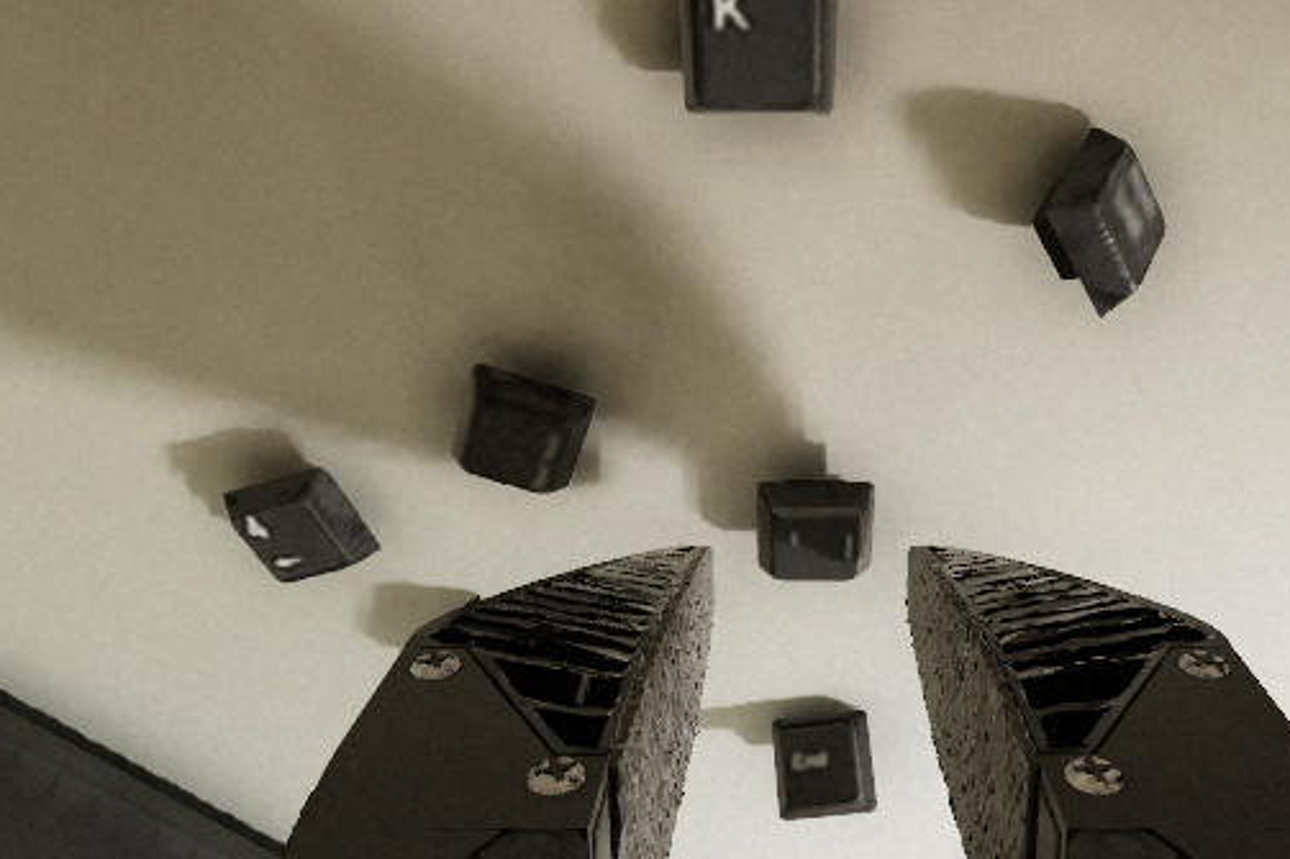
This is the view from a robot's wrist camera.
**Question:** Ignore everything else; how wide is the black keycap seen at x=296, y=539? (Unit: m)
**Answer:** Roughly 0.016 m.

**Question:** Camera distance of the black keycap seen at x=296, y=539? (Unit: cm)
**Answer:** Roughly 16.3 cm.

